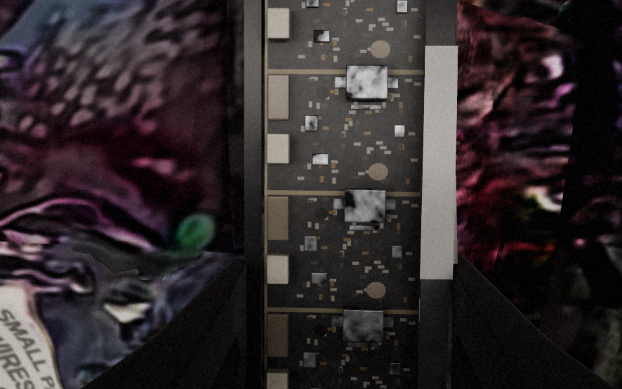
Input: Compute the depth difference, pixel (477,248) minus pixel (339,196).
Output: about 45 millimetres
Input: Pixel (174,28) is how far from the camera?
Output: about 154 millimetres
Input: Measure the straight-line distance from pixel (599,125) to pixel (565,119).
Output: about 9 millimetres
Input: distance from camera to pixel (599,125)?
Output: about 148 millimetres
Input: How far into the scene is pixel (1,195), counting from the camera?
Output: about 159 millimetres
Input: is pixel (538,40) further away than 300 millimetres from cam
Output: no
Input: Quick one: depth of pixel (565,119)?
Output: about 147 millimetres
